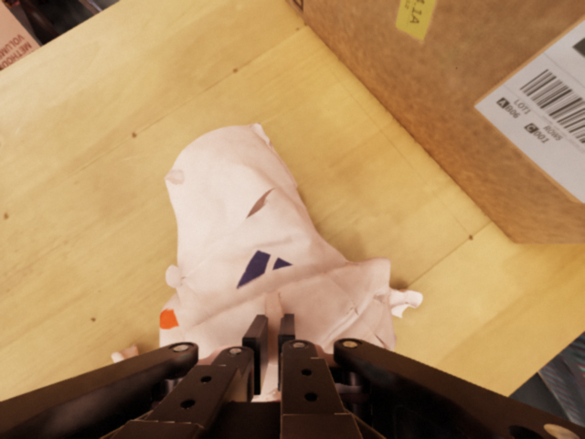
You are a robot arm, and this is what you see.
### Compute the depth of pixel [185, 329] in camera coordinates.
roughly 16 cm

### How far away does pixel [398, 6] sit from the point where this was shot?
roughly 17 cm

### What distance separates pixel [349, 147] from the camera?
roughly 26 cm

